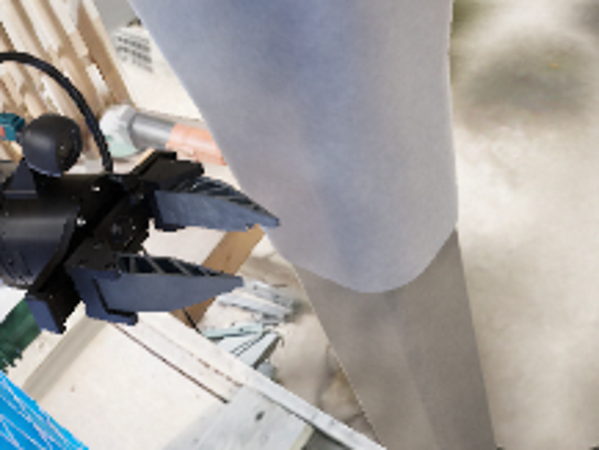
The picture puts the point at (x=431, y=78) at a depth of 0.42 m.
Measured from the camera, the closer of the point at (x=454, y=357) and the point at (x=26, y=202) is the point at (x=26, y=202).
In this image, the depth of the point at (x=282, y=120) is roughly 0.40 m.
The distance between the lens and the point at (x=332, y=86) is 0.36 m.
